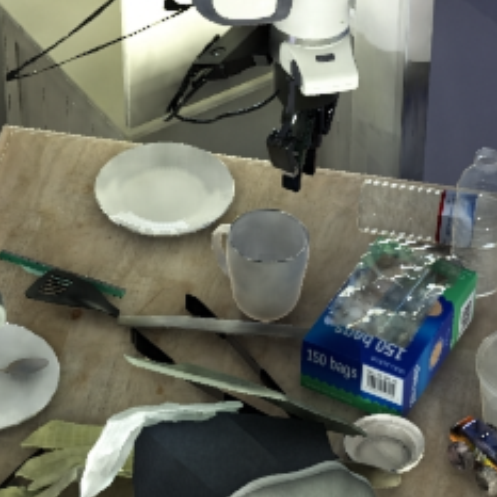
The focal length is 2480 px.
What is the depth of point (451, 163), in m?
4.506
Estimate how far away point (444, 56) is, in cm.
473.6
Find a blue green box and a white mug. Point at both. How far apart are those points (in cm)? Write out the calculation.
Blue green box: pixel (421, 325), depth ~ 276.3 cm
White mug: pixel (274, 291), depth ~ 283.5 cm
Difference in the image plane ~ 16.6 cm
Depth difference = 283.5 - 276.3 = 7.2 cm
Straight-line distance = sqrt(difference in the image plane**2 + depth difference**2) = sqrt(16.6**2 + 7.2**2) = 18.1 cm
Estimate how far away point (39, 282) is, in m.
2.876
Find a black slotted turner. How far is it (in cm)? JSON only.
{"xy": [73, 291], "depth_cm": 289.1}
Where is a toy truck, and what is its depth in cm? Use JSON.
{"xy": [491, 442], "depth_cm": 268.6}
